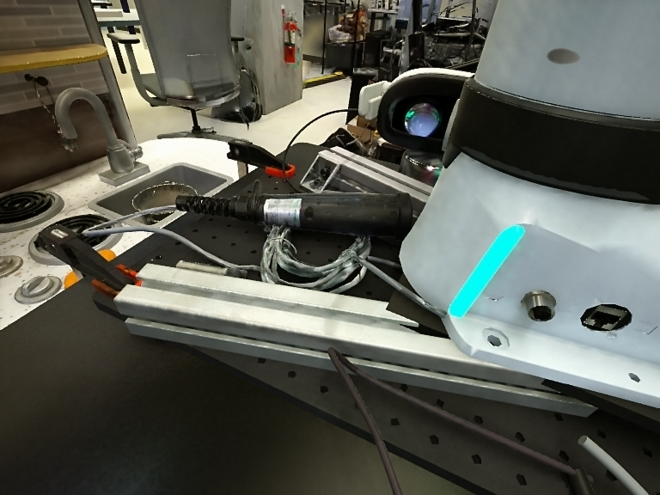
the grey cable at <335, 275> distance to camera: 10.9 inches
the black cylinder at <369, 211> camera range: 12.2 inches
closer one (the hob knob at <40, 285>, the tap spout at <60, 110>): The hob knob
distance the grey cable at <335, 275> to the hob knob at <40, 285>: 17.9 inches
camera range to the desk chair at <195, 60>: 63.0 inches
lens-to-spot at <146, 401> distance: 8.5 inches
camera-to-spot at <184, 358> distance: 9.5 inches
